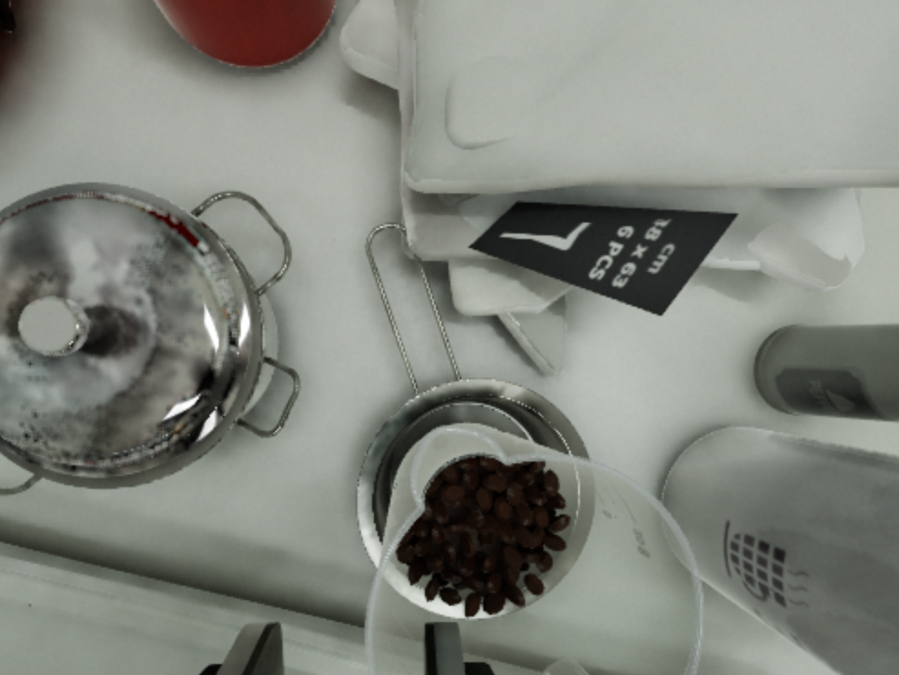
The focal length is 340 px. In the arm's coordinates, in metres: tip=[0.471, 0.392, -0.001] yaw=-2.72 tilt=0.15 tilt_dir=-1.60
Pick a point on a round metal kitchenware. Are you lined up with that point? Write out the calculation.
Round metal kitchenware: pixel (139, 338)
Where the gripper would land: (370, 517)
Gap right in the picture ≈ -0.069 m
Gap up in the picture ≈ 0.070 m
Picture right, in the arm's axes = (cos(yaw), sin(yaw)) = (cos(-2.72), sin(-2.72)) = (-0.912, -0.409)
Picture up, in the arm's axes = (-sin(yaw), cos(yaw)) = (0.409, -0.912)
Move = gap right * picture right + gap up * picture up = -0.069 * (-0.912, -0.409) + 0.070 * (0.409, -0.912) = (0.092, -0.036) m
Goal = tip + move = (0.471, 0.392) + (0.092, -0.036) = (0.563, 0.356) m
Distance to move = sqrt(0.092^2 + (-0.036)^2) = 0.099 m
Lined up (within 0.02 m)? 0.099 >= 0.02, so no
